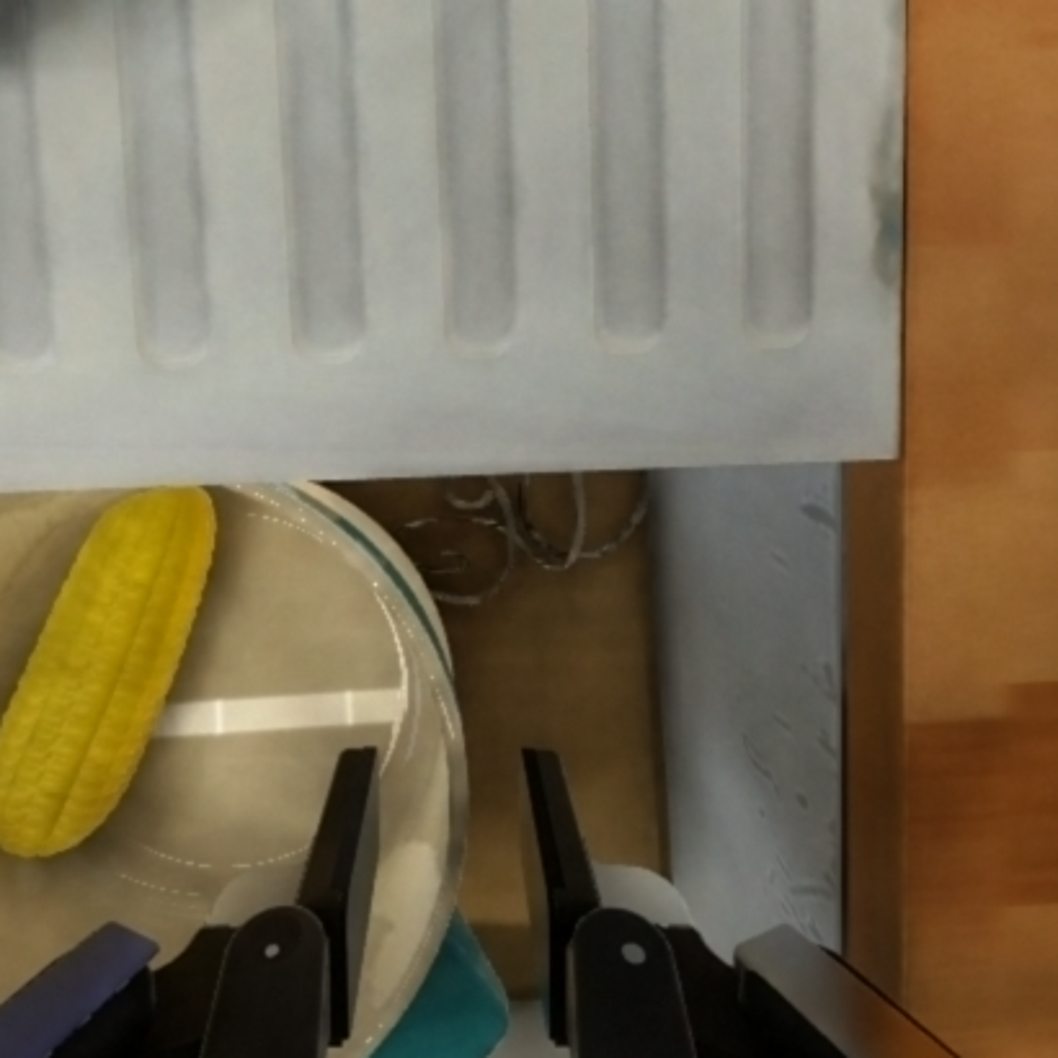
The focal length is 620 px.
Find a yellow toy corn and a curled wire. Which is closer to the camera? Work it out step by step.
Yellow toy corn: at (76, 667), depth ≈ 13.6 cm
Curled wire: at (579, 496), depth ≈ 16.3 cm
Depths: 13.6 < 16.3
Closer to the camera: yellow toy corn
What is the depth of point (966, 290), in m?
0.08
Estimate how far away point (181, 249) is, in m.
0.07
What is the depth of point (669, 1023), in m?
0.07
